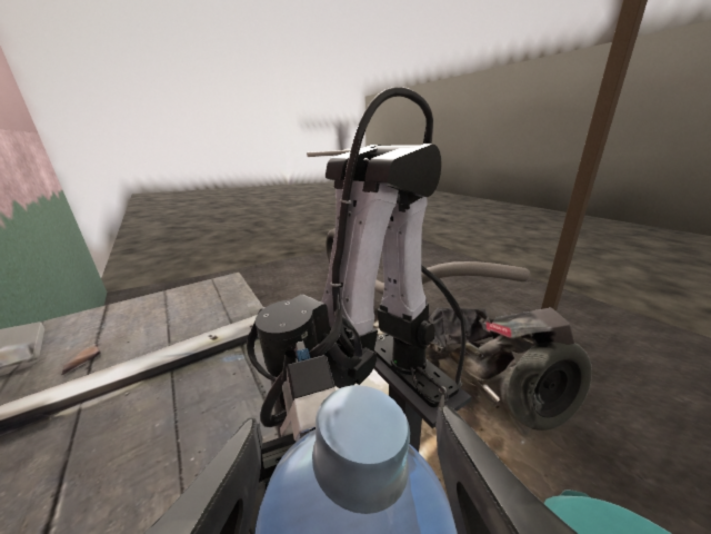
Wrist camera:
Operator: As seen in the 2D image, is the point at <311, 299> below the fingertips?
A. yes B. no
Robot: B. no
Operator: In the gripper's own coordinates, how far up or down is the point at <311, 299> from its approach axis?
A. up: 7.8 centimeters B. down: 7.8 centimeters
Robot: B. down: 7.8 centimeters
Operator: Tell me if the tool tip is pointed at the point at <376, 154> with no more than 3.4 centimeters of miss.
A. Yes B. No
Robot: B. No
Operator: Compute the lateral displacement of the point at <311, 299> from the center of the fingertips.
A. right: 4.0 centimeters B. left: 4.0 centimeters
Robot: B. left: 4.0 centimeters
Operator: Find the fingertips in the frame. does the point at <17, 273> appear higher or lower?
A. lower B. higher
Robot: B. higher
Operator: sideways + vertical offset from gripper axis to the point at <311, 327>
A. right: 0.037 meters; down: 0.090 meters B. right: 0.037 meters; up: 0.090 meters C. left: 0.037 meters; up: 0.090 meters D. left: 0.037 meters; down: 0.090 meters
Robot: D. left: 0.037 meters; down: 0.090 meters
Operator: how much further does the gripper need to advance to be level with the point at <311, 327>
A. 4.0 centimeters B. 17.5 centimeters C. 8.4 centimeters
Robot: B. 17.5 centimeters
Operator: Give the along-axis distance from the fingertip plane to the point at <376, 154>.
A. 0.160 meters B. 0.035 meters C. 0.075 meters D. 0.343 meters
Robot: D. 0.343 meters
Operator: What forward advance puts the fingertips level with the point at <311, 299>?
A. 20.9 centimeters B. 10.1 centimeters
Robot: A. 20.9 centimeters
